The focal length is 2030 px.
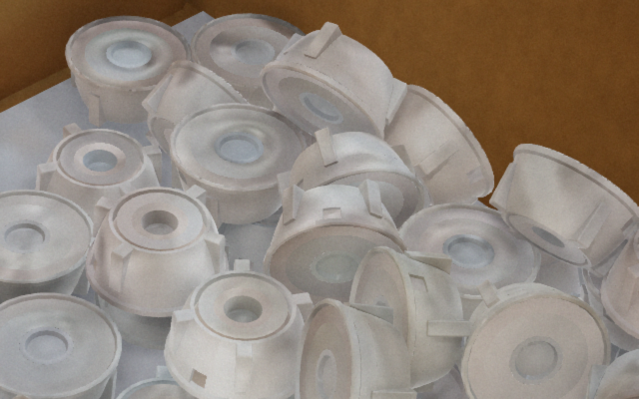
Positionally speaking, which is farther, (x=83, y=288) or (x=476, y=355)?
(x=83, y=288)

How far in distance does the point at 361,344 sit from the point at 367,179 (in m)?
0.058

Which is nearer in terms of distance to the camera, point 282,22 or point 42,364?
point 42,364

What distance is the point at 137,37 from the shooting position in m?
0.628

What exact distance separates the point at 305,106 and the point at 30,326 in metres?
0.097

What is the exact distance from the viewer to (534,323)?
50.2cm

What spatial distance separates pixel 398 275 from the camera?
50.2cm

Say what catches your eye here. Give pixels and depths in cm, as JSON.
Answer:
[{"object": "white plastic holder", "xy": [354, 81], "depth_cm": 54.0}]

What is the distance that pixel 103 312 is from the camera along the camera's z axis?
533 mm

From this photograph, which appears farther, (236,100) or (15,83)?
(15,83)

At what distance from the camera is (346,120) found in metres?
0.552

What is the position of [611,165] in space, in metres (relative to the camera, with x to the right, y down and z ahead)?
(0.082, -0.010, 0.573)

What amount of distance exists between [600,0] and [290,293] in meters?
0.121

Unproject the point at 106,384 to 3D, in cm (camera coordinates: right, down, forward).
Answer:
(-5.5, 4.8, 52.5)

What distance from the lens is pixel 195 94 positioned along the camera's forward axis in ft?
1.919

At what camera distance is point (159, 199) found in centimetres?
54.3

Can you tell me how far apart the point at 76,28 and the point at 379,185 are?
14.7 cm

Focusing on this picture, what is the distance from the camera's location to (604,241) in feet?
1.699
